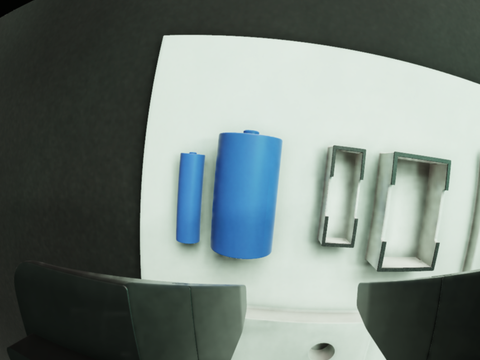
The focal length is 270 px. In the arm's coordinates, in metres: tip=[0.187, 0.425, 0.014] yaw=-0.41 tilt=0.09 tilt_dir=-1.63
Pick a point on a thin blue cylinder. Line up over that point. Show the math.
Thin blue cylinder: pixel (186, 183)
Spot straight below the gripper: (292, 249)
Gap right in the picture ~ -0.057 m
Gap up in the picture ~ 0.040 m
Picture right, in the arm's axes = (cos(yaw), sin(yaw)) = (cos(-0.41), sin(-0.41)) = (0.917, -0.399)
Picture up, in the arm's axes = (-sin(yaw), cos(yaw)) = (0.399, 0.917)
Move = gap right * picture right + gap up * picture up = -0.057 * (0.917, -0.399) + 0.040 * (0.399, 0.917) = (-0.036, 0.059) m
Goal = tip + move = (0.187, 0.425) + (-0.036, 0.059) = (0.151, 0.484) m
Distance to move = sqrt((-0.036)**2 + 0.059**2) = 0.069 m
Lined up before moving (within 0.02 m)? 0.069 >= 0.02, so no
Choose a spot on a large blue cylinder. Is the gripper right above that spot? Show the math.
Large blue cylinder: pixel (241, 181)
Spot straight below the gripper: (292, 249)
Gap right in the picture ~ -0.025 m
Gap up in the picture ~ 0.043 m
Picture right, in the arm's axes = (cos(yaw), sin(yaw)) = (cos(-0.41), sin(-0.41)) = (0.917, -0.399)
Picture up, in the arm's axes = (-sin(yaw), cos(yaw)) = (0.399, 0.917)
Move = gap right * picture right + gap up * picture up = -0.025 * (0.917, -0.399) + 0.043 * (0.399, 0.917) = (-0.006, 0.049) m
Goal = tip + move = (0.187, 0.425) + (-0.006, 0.049) = (0.181, 0.474) m
Distance to move = sqrt((-0.006)**2 + 0.049**2) = 0.049 m
Lined up (within 0.02 m)? 0.049 >= 0.02, so no
